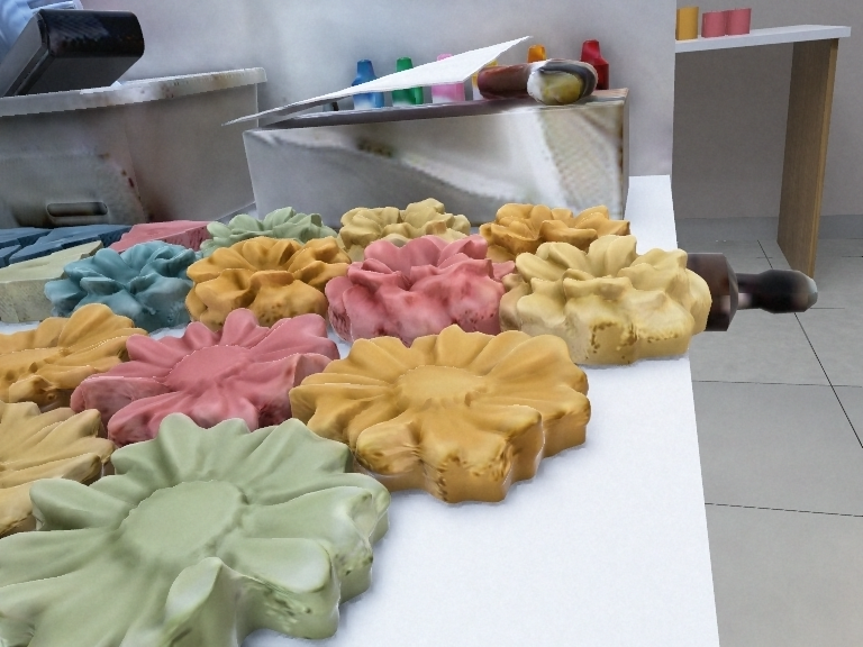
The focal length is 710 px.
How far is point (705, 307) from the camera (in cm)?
17.2
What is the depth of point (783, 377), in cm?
171.8
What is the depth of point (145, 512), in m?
0.108
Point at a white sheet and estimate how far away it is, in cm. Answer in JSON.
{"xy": [439, 74], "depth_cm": 25.4}
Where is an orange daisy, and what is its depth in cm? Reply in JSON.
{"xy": [481, 433], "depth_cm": 12.3}
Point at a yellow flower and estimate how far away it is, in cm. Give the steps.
Location: (596, 325)
Endpoints: (501, 299), (711, 299)
Apparent size = 711 - 501 = 210 px
Real size ≈ 5.1 cm
Distance from the camera = focal length × real size / apparent size = 710 × 5.1 / 210 = 17.2 cm
